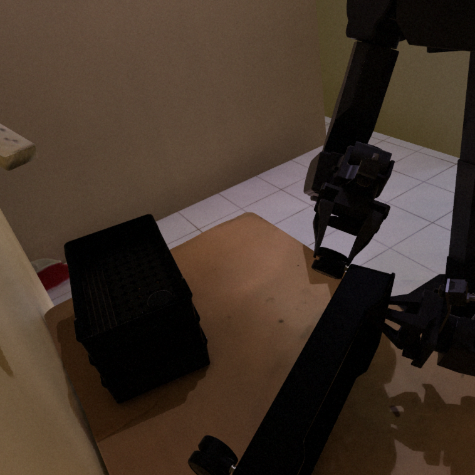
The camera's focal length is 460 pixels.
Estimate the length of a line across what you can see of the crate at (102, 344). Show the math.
Actual size ~ 19.6 cm
Opposite edges: (73, 305), (175, 263)
Size in the image = sqrt((175 - 73)**2 + (305 - 263)**2) = 110 px
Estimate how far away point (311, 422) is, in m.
0.488
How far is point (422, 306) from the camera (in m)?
0.642
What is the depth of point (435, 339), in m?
0.610
